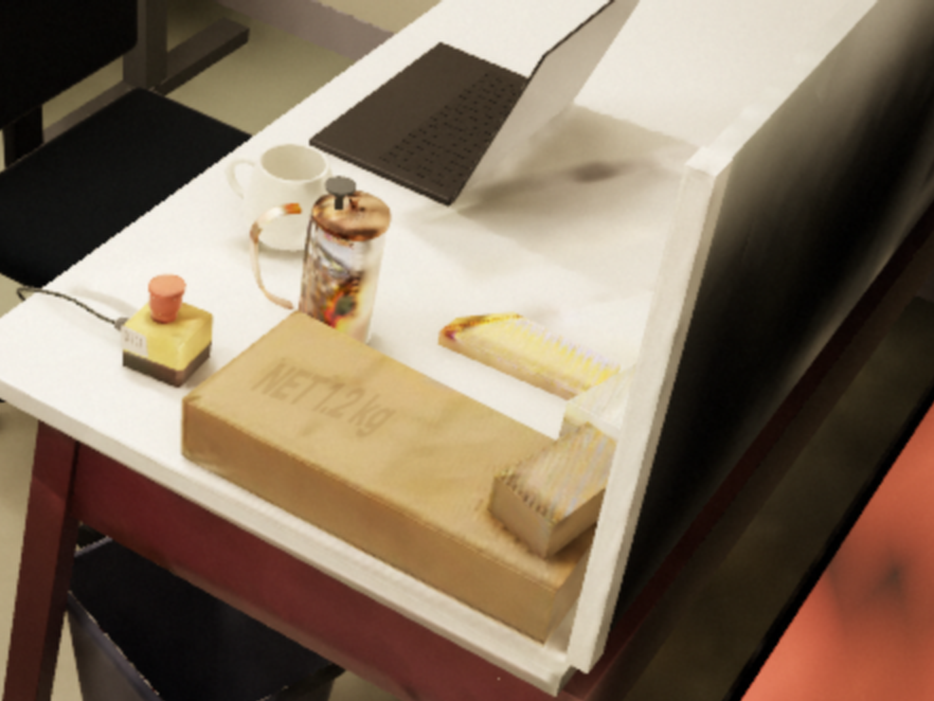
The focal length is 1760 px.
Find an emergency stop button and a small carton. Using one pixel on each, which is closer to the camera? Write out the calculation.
Emergency stop button: at (174, 337), depth: about 187.6 cm
Small carton: at (575, 490), depth: about 167.0 cm
Comparison: 167.0 < 187.6
Closer to the camera: small carton
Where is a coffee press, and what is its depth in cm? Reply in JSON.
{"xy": [358, 206], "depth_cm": 189.2}
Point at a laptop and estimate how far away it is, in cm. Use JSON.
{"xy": [447, 106], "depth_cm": 235.0}
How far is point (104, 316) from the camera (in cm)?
195.1
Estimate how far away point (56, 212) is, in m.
2.58
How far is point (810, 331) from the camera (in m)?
1.93
